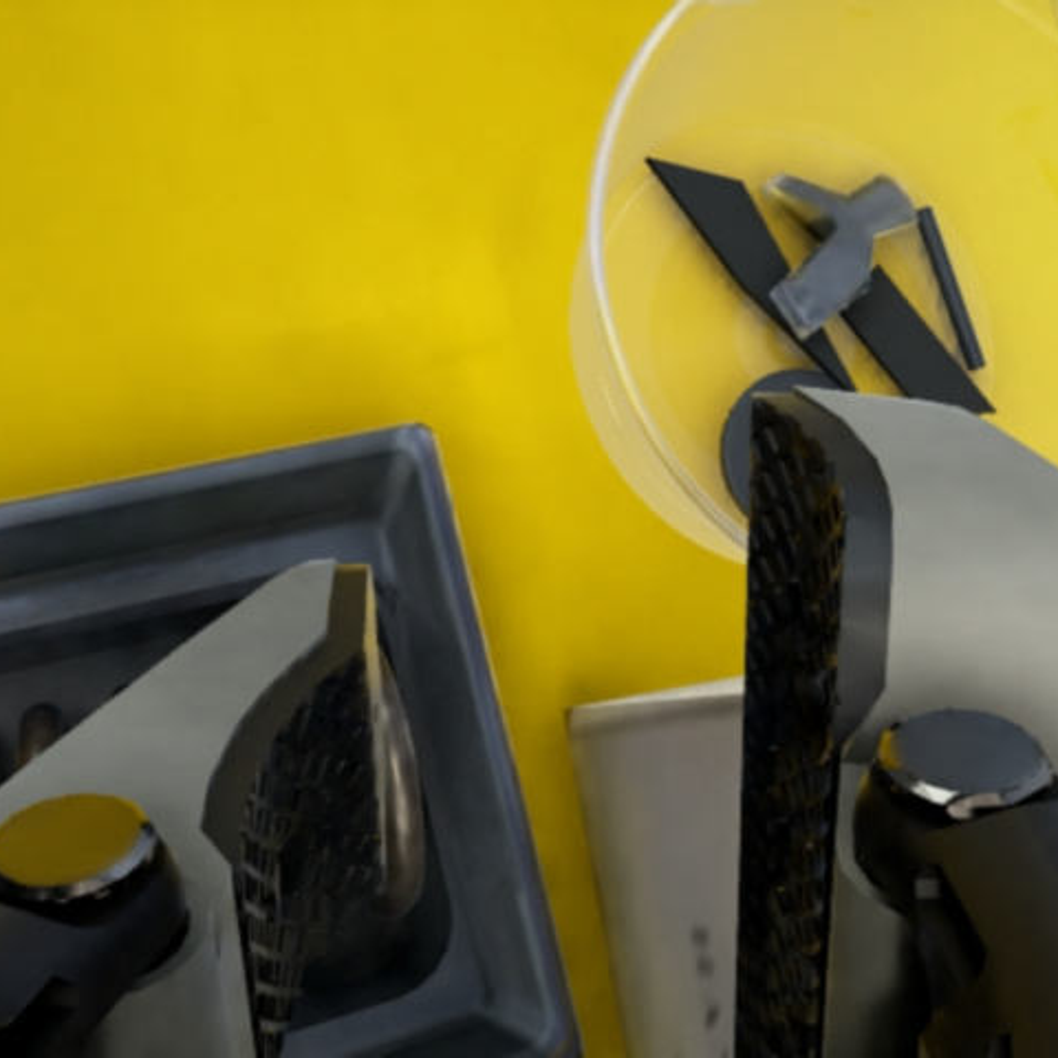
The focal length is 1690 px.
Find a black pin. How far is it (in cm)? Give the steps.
Position in the image: (946, 267)
Opposite edges: (921, 207), (977, 369)
Size in the image = √((977 − 921)² + (369 − 207)²) = 171 px
Physical size ≈ 4.0 cm
Distance from the camera = focal length × physical size / size in the image = 1690 × 4.0 / 171 = 39.5 cm
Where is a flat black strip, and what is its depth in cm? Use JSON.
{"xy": [763, 267], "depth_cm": 37.4}
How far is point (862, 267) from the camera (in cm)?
38.0
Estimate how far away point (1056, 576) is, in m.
0.086
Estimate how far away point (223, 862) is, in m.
0.092
